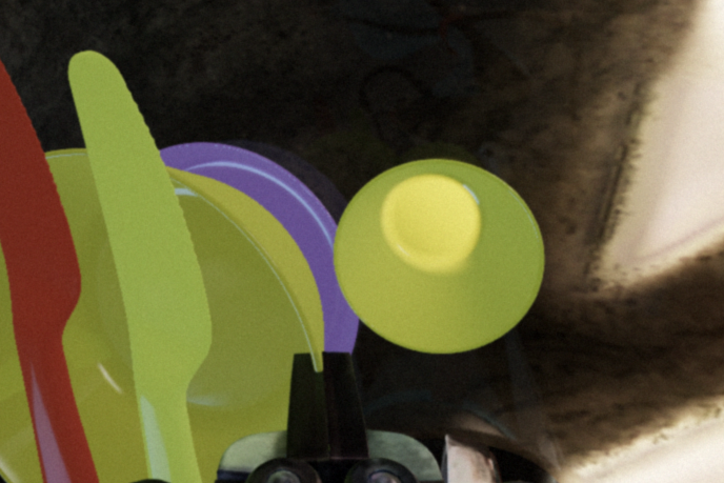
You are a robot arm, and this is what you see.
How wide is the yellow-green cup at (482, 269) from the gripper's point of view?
7.7 cm
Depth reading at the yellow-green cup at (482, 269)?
21.6 cm
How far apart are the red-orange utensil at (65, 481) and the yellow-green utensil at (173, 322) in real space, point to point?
5.9 cm
